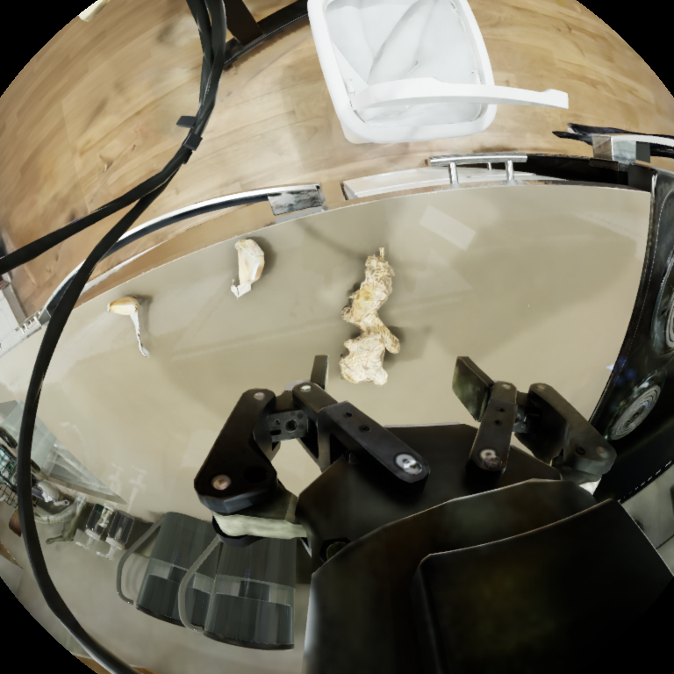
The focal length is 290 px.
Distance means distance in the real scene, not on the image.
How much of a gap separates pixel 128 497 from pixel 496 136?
165.5 centimetres

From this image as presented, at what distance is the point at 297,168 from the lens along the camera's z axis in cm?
91.3

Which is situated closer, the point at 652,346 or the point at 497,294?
the point at 497,294

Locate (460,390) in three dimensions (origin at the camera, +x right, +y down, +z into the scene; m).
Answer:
(0.070, 0.031, 0.149)

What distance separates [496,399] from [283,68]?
1181 mm

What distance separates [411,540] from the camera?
1.37 inches

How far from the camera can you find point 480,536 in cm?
3.0

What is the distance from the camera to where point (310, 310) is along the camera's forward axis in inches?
8.38

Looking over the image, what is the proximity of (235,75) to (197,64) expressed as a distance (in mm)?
184

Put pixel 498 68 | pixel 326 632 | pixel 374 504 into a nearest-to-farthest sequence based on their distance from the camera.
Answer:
pixel 326 632
pixel 374 504
pixel 498 68

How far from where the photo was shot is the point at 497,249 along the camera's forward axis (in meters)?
0.183

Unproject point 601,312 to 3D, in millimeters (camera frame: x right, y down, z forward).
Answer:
(280, -26, 209)

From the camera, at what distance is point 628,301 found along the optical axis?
19.9 cm

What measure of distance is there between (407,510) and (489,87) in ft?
1.095

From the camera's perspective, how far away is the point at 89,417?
306 mm

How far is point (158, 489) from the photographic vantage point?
1.361 ft

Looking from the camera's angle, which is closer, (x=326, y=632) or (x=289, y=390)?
(x=326, y=632)
